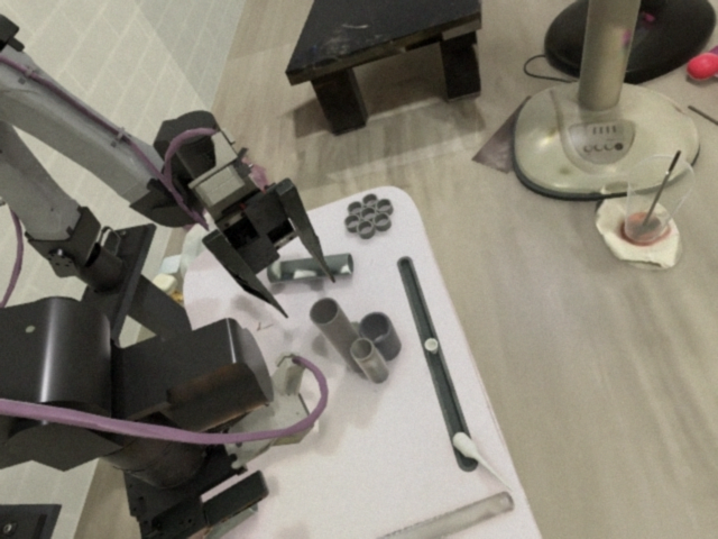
**Question:** depth of the white dropper @ (x=471, y=450)
In cm, please. Reply in plain English.
**Answer:** Depth: 46.4 cm.

**Question:** Camera-to-tissue @ (x=620, y=247) range? In cm, please. Reply in plain English.
**Answer:** Somewhere near 82.9 cm.

**Question:** Which one is deeper in the image, the spot at pixel (x=673, y=52) or the pipe @ (x=339, y=338)? Reply in plain English.
**Answer:** The spot at pixel (x=673, y=52) is further away.

**Question:** Tell me the distance from the viewpoint to the long thin grey strip @ (x=456, y=521). In cm, please. Reply in plain English.
**Answer:** 44.6 cm or so.

**Question:** Now determine: the black table @ (x=402, y=27) or the spot at pixel (x=550, y=43), which is farther from the camera? Reply in plain English.
**Answer:** My answer is the spot at pixel (x=550, y=43).

